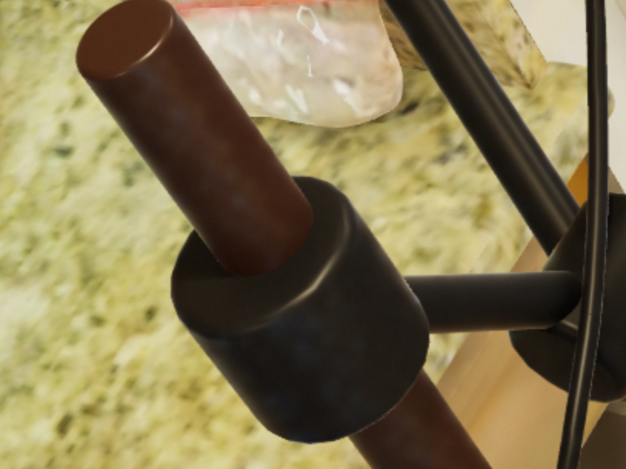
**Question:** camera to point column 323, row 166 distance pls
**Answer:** The photo places point column 323, row 166 at a depth of 155cm.

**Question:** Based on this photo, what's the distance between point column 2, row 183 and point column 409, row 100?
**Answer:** Straight-line distance, point column 2, row 183 to point column 409, row 100: 28cm.

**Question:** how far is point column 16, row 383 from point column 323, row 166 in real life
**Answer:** The straight-line distance between point column 323, row 166 and point column 16, row 383 is 21cm.

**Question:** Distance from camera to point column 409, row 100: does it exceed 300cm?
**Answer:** nope

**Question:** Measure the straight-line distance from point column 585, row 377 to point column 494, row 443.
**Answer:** The vector from point column 585, row 377 to point column 494, row 443 has a length of 77cm.

